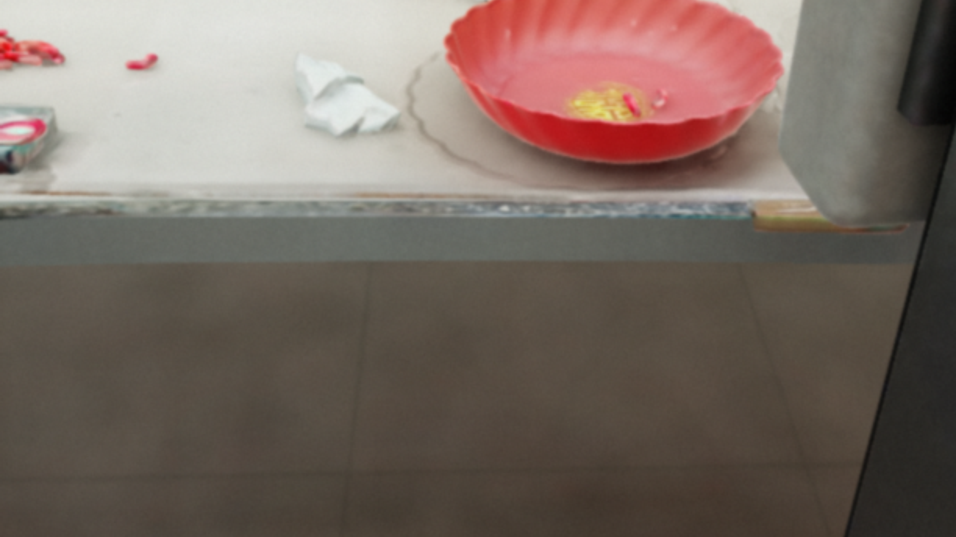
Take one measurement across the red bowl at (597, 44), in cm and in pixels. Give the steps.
Actual size ≈ 24.3 cm
Edge pixels: (445, 58), (774, 86)
Size in pixels = √((774 − 445)² + (86 − 58)²) = 330 px
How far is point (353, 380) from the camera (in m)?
1.658
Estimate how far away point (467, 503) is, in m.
1.482
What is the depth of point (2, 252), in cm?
73.8
